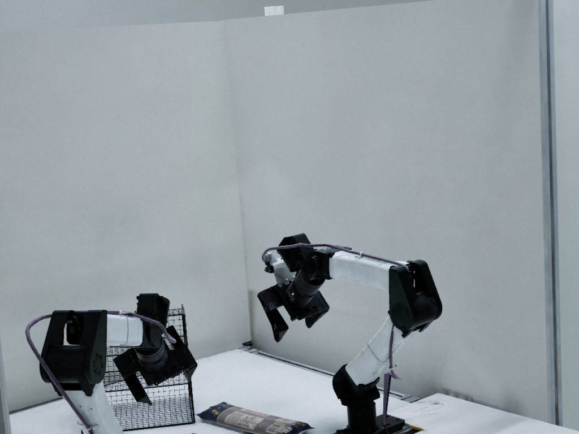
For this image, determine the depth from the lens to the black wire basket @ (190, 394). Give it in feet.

8.6 feet

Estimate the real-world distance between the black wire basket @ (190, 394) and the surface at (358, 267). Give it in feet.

2.2 feet

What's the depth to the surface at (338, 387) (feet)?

7.3 feet

